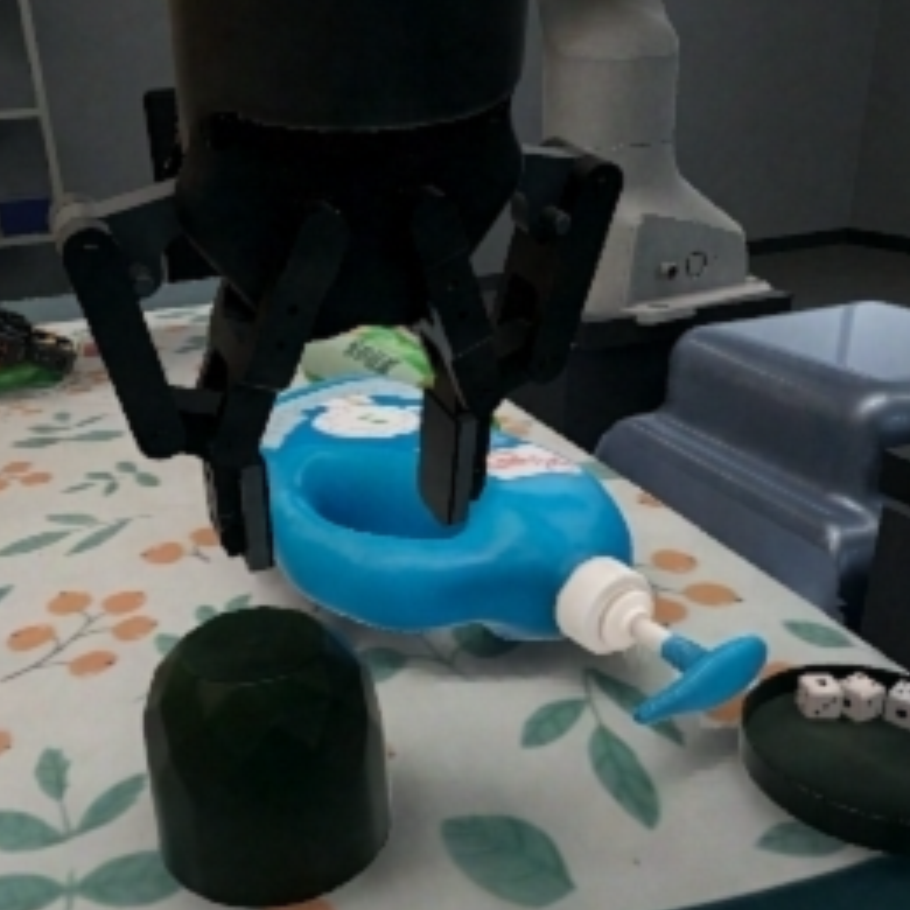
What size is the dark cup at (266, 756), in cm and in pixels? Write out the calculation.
Actual size ≈ 8.9 cm
Edge pixels: (248, 609), (285, 905)
Size in the image = √((285 − 248)² + (905 − 609)²) = 298 px
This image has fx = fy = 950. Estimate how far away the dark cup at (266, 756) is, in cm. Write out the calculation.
Depth = focal length × actual size / size in the image = 950 × 8.9 / 298 = 28.4 cm
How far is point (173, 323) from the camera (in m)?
1.01
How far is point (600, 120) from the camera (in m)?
0.78
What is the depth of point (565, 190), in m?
0.24
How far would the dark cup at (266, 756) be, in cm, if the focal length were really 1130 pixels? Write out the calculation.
Depth = focal length × actual size / size in the image = 1130 × 8.9 / 298 = 33.7 cm
